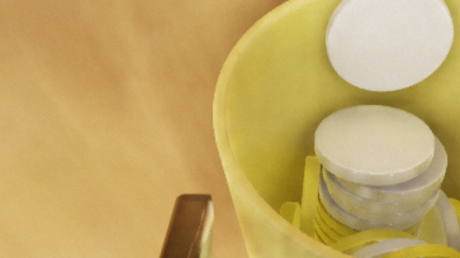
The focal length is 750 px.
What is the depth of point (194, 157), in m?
0.208
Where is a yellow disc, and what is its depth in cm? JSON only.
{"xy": [311, 176], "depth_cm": 18.0}
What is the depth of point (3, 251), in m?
0.238
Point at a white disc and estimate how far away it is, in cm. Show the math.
Location: (398, 36)
Edge pixels: (325, 34), (453, 34)
Size in pixels = 453 − 325 = 128 px
True size ≈ 2.9 cm
Distance from the camera = focal length × true size ÷ size in pixels = 750 × 2.9 ÷ 128 = 17.0 cm
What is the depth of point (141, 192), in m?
0.218
